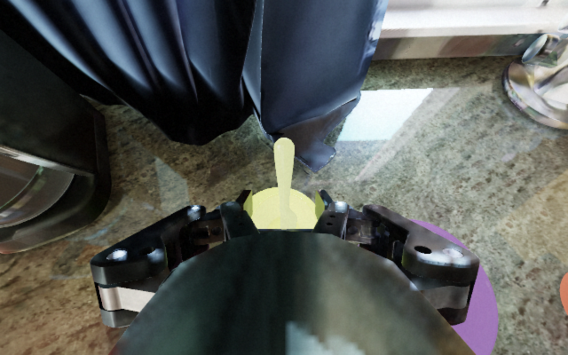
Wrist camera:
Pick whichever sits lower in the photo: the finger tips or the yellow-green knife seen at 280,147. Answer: the finger tips
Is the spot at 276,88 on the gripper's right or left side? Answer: left
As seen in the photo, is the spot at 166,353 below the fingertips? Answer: yes
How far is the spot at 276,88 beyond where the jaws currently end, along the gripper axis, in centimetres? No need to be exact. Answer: around 15 cm
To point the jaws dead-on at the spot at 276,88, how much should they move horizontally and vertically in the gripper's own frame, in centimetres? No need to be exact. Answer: left by 1 cm; up by 12 cm
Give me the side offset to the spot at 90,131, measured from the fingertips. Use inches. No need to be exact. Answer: left by 13 in
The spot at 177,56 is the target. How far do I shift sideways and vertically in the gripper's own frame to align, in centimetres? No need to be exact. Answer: left by 16 cm; up by 17 cm
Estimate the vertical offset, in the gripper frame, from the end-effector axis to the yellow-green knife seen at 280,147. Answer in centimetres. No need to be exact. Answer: up by 4 cm
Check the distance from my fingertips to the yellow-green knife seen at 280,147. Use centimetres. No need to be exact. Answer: around 6 cm
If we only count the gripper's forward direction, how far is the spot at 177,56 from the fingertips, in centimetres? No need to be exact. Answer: around 17 cm
